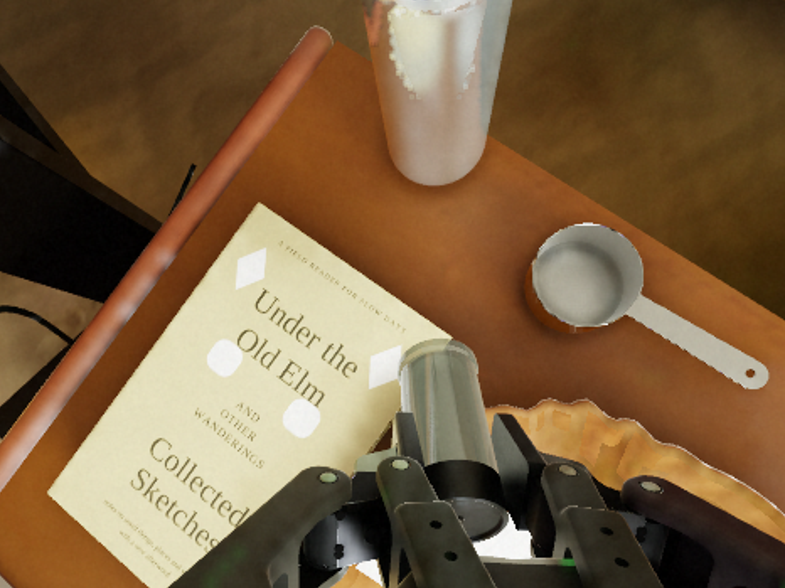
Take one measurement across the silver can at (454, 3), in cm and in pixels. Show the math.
Real size ≈ 5.4 cm
Endpoints: (362, 3), (512, 3)
Apparent size = 512 - 362 = 150 px
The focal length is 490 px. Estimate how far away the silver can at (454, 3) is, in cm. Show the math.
Distance = focal length * real size / apparent size = 490 * 5.4 / 150 = 17.6 cm
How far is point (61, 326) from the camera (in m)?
0.831
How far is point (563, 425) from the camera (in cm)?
23.5
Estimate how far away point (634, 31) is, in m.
0.738
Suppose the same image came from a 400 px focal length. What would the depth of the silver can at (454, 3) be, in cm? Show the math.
Distance = focal length * real size / apparent size = 400 * 5.4 / 150 = 14.4 cm
